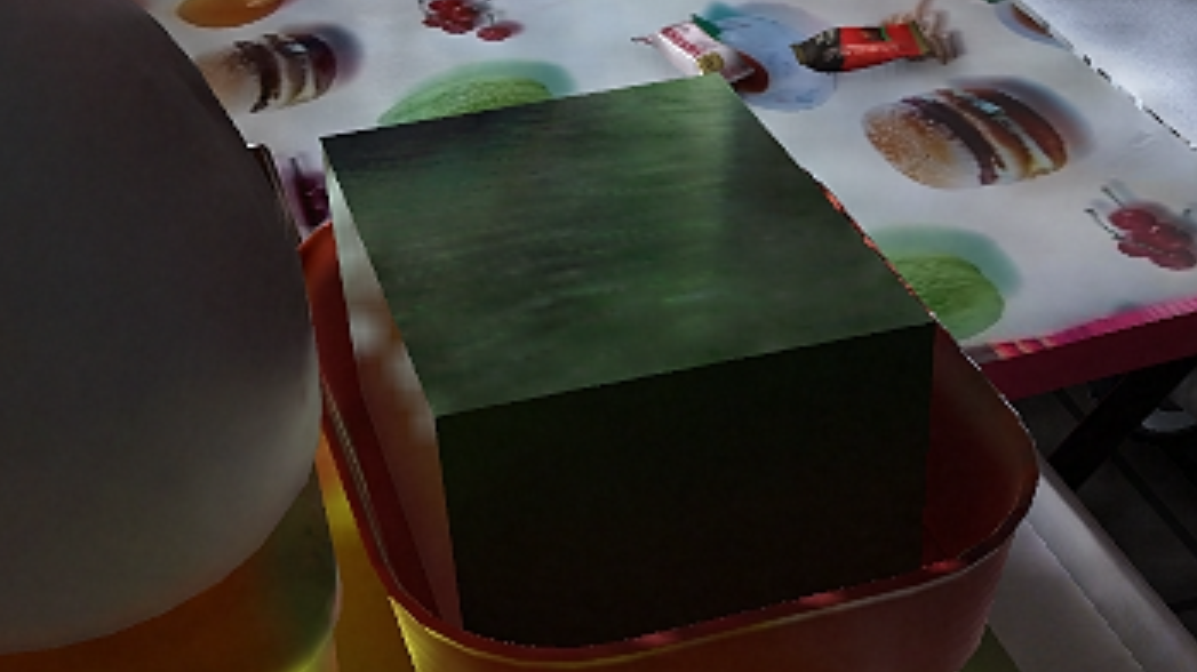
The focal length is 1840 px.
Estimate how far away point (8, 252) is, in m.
0.31
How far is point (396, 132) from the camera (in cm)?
55.8
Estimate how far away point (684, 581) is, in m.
0.48
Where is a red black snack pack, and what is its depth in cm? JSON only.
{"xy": [828, 56], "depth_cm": 96.2}
